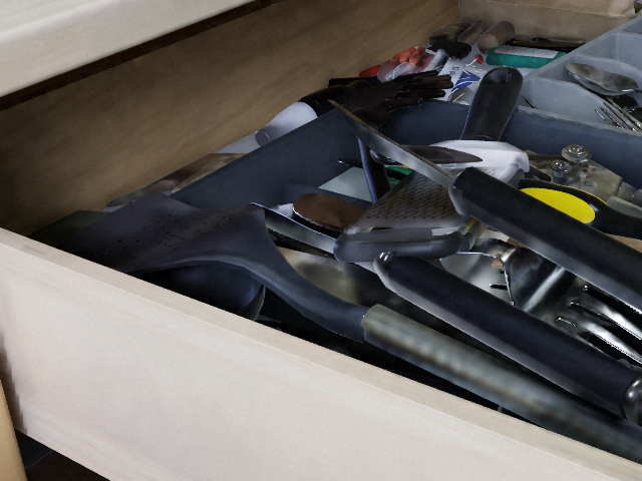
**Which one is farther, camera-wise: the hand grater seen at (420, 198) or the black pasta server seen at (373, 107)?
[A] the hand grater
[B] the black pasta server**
[B]

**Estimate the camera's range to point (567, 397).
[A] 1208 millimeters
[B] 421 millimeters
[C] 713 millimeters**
[B]

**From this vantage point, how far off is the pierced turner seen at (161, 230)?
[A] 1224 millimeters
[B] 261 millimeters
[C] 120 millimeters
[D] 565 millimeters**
[D]

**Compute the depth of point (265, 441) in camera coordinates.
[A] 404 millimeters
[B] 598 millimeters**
[A]

